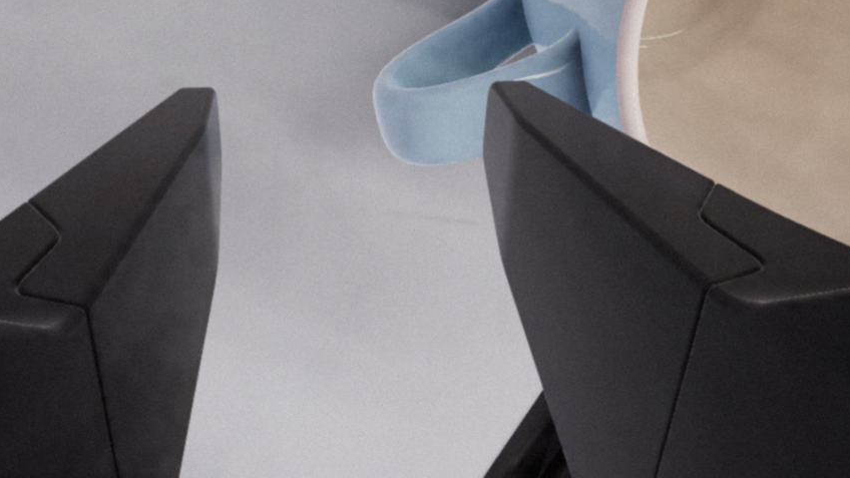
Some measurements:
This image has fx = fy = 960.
Q1. How far is the point at (828, 185) displaced sideways from the gripper fingers? [m] Number only. Count right as positive.
A1. 0.096

Q2. How far forward until the jaws are level with the point at (828, 185)? [m] Number only.
A2. 0.052

